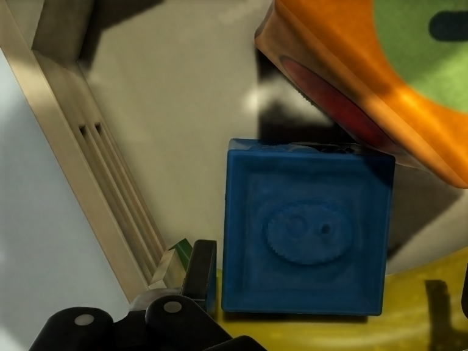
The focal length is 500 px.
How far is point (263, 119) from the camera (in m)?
0.212
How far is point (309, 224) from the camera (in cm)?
16.6
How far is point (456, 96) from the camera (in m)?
0.132
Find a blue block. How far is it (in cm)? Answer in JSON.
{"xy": [278, 236], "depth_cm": 16.6}
